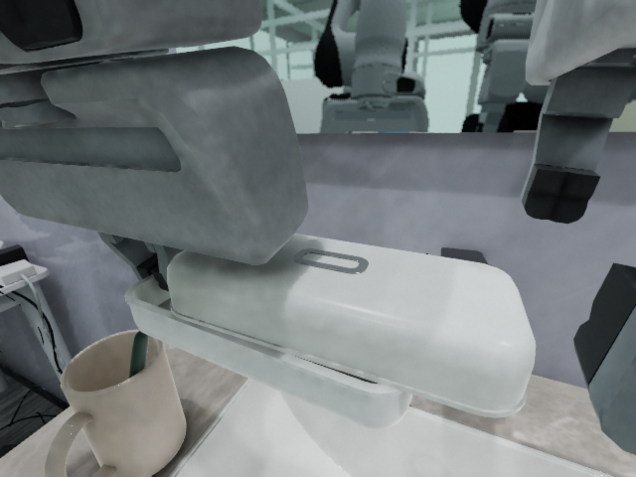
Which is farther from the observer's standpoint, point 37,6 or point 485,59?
point 485,59

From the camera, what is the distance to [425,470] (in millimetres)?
341

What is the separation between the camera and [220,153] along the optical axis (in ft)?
0.29

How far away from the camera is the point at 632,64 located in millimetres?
92

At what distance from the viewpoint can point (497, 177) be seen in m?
0.31

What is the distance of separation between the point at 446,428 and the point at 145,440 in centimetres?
29.2

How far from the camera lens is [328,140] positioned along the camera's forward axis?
374mm

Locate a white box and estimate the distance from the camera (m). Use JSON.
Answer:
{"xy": [152, 299], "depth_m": 0.181}

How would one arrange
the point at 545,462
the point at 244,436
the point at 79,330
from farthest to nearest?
the point at 79,330
the point at 244,436
the point at 545,462

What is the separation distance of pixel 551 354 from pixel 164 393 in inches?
16.51

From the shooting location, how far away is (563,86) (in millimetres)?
103

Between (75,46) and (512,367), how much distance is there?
0.481 feet

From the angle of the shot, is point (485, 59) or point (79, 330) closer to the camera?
point (485, 59)

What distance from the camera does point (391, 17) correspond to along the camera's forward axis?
28.5 cm

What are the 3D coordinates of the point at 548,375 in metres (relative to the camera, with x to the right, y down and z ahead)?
(0.277, 0.165, 0.363)

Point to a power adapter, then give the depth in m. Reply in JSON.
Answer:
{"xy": [7, 255], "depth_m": 0.784}

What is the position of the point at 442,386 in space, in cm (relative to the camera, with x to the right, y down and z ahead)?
(4.0, 4.8, 9.8)

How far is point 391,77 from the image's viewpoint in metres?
0.30

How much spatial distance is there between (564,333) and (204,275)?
15.65 inches

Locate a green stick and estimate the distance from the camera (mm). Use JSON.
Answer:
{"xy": [141, 340], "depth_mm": 224}
